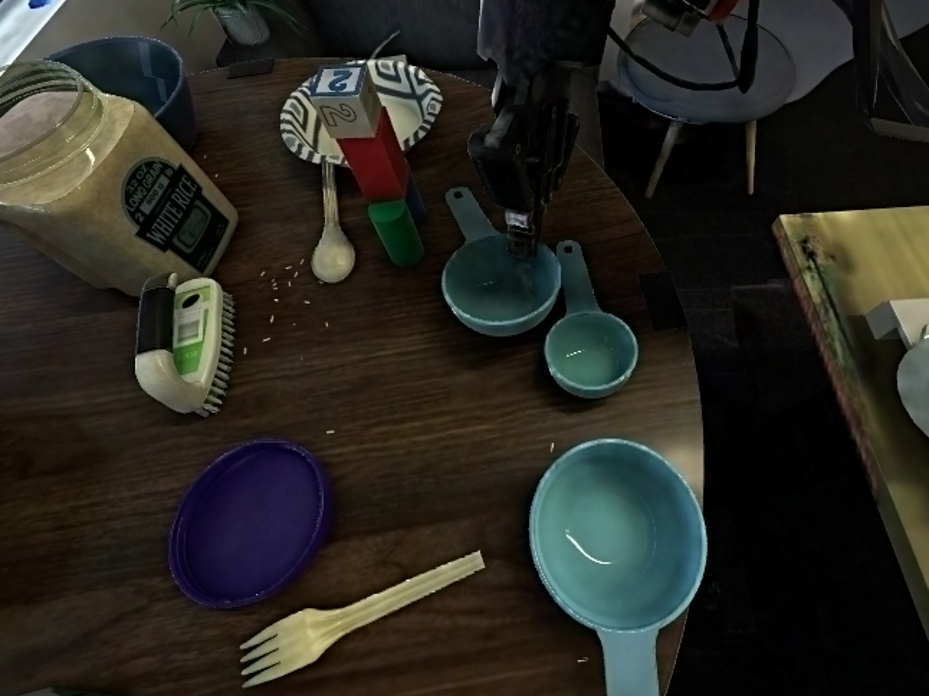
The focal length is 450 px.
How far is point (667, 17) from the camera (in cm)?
20.6
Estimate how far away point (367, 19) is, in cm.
140.4
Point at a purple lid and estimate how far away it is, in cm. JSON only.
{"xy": [226, 560], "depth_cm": 28.3}
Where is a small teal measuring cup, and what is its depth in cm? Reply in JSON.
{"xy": [596, 364], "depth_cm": 33.1}
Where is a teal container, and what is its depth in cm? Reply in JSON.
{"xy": [633, 534], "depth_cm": 27.9}
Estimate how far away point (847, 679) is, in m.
1.073
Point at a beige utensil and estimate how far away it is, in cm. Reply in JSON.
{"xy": [294, 633], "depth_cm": 25.3}
